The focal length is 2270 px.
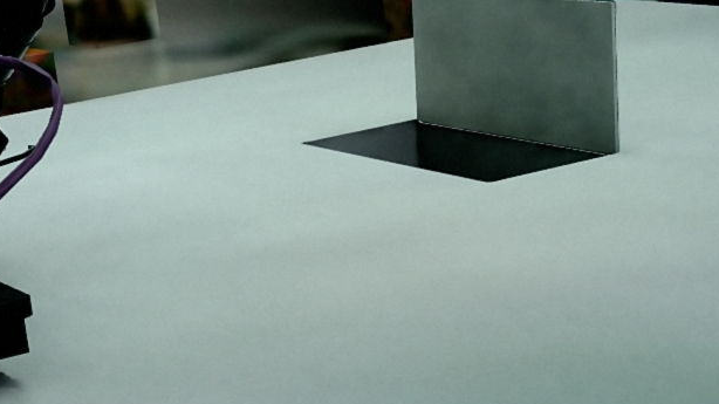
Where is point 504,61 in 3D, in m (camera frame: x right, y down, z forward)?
(0.112, -0.108, 1.750)

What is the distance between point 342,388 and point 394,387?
27 mm

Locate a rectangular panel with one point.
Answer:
[555,46]

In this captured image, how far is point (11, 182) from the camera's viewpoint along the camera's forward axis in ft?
3.70

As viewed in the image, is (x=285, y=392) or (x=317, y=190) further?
(x=317, y=190)

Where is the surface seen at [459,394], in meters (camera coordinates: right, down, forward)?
(0.048, 0.092, 1.081)

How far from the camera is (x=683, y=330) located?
3.744 feet

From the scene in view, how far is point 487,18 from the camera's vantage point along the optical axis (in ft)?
5.79

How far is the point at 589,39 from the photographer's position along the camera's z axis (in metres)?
1.64

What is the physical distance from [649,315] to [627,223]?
8.92 inches

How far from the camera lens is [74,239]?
1.56 metres

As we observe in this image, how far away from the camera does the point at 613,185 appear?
59.71 inches

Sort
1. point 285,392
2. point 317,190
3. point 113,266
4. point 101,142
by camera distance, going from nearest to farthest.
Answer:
point 285,392 → point 113,266 → point 317,190 → point 101,142

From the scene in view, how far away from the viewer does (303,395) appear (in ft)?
3.65

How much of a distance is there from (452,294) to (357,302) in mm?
54

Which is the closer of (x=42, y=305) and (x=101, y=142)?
(x=42, y=305)

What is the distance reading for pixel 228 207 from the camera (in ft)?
5.27

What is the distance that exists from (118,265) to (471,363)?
39.5 centimetres
